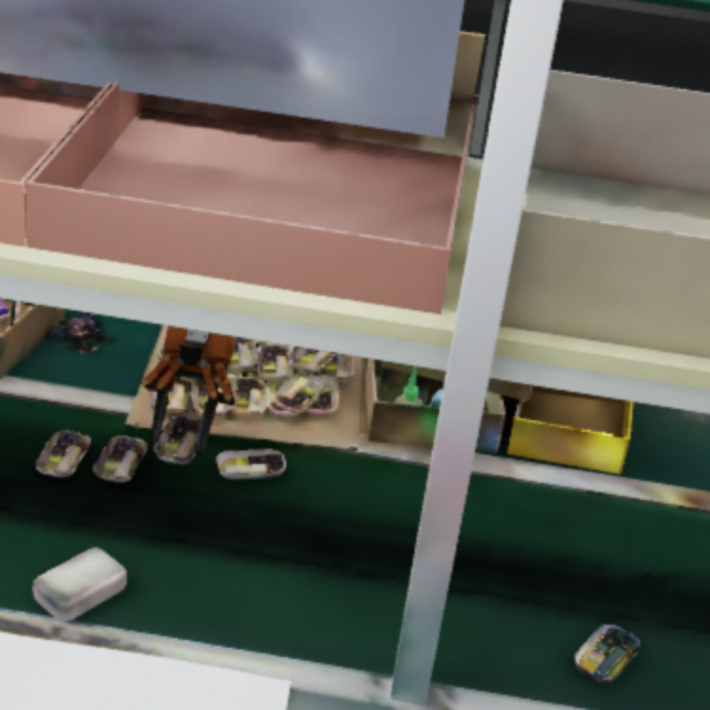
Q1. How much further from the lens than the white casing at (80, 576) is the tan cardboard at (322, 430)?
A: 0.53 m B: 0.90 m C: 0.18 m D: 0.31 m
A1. D

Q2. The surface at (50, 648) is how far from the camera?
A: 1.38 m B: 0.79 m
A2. A

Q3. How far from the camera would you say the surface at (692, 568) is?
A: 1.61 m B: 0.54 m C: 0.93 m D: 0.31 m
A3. A

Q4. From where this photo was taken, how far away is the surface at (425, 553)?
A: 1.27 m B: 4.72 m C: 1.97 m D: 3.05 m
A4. A

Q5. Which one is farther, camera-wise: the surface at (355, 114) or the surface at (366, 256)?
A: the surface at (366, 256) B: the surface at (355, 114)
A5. B

